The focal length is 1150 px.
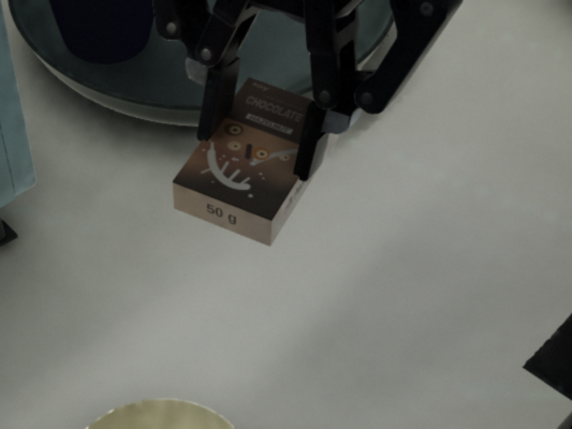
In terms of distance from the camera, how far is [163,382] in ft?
1.884

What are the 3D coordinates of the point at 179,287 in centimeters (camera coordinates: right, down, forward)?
(-5.7, 3.9, 61.4)

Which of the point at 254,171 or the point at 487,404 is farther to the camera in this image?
the point at 487,404

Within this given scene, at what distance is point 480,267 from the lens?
0.631 m

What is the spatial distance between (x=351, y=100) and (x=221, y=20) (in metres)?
0.065

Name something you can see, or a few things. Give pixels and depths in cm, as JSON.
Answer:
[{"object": "small brown box", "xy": [223, 171], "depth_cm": 50.9}]

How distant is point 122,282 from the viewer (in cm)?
61.6

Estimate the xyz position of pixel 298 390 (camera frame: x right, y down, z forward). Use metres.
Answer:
(0.006, 0.088, 0.574)

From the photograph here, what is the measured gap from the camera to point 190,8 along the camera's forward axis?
1.663ft

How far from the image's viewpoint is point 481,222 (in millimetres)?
653

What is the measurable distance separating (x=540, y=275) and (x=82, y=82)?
0.283 metres

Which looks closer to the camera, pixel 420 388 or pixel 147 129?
pixel 420 388

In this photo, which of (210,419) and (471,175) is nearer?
(210,419)

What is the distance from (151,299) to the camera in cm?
60.9

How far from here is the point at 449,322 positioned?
0.605 m

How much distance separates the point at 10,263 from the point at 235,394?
148mm

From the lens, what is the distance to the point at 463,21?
0.775m

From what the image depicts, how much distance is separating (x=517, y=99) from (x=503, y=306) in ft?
0.550
